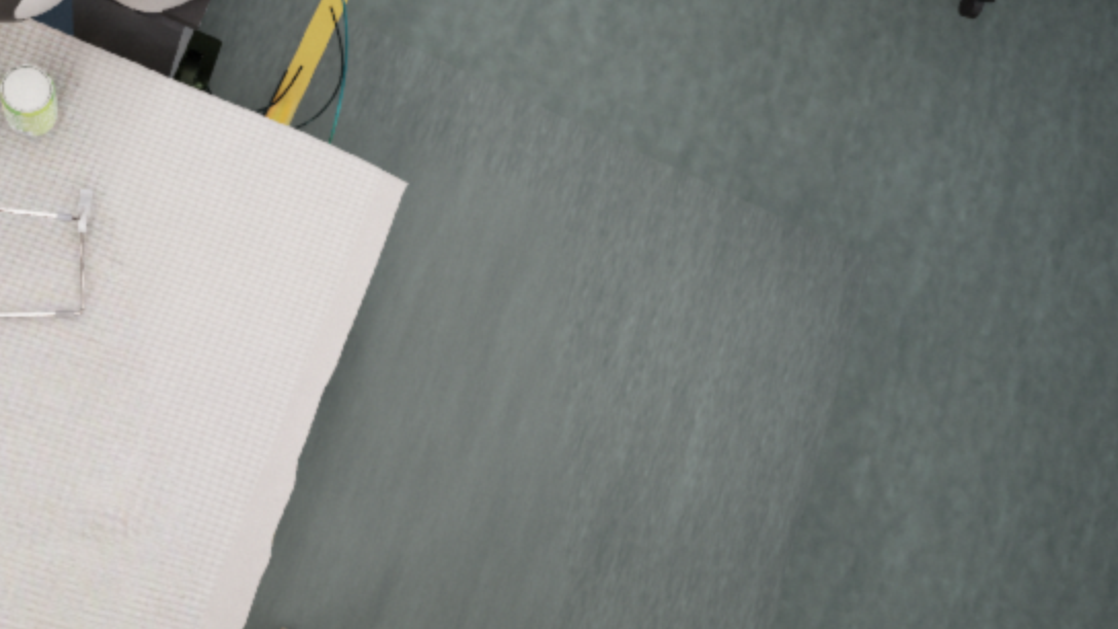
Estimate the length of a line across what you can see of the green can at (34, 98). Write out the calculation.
True size ≈ 5.6 cm
Endpoints: (2, 107), (55, 93)
Size in the image = √((55 - 2)² + (107 - 93)²) = 55 px
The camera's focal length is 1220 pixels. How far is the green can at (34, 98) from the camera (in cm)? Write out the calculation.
Distance = focal length · true size / size in the image = 1220 · 5.6 / 55 = 124.2 cm
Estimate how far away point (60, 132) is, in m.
1.444
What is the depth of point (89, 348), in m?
1.423
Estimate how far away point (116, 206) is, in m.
1.453
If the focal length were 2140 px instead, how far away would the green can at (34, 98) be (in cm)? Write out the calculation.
Distance = focal length · true size / size in the image = 2140 · 5.6 / 55 = 217.9 cm
